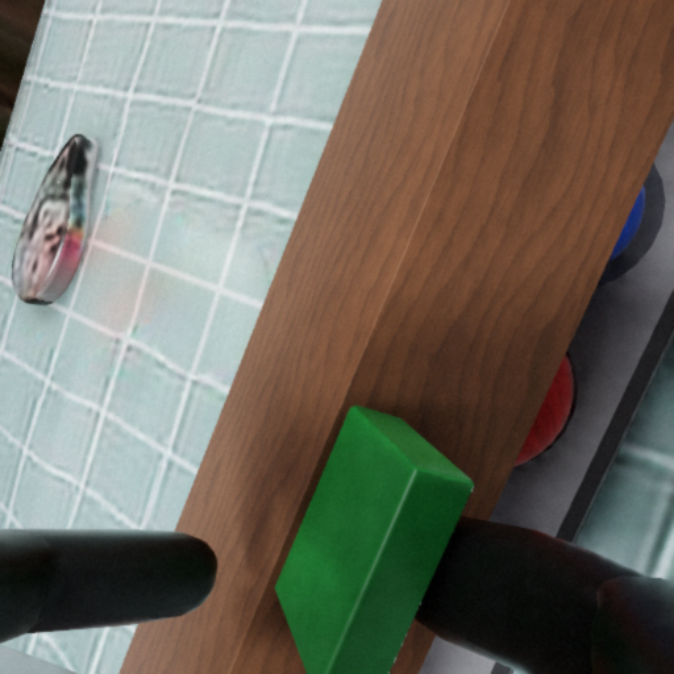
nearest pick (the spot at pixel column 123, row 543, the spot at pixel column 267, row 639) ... spot at pixel column 123, row 543
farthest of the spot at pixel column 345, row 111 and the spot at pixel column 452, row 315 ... spot at pixel column 345, row 111
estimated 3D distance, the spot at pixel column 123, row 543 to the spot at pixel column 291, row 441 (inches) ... 1.5
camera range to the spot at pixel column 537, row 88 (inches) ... 4.1
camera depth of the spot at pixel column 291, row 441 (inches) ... 4.8
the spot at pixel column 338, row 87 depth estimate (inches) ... 9.3
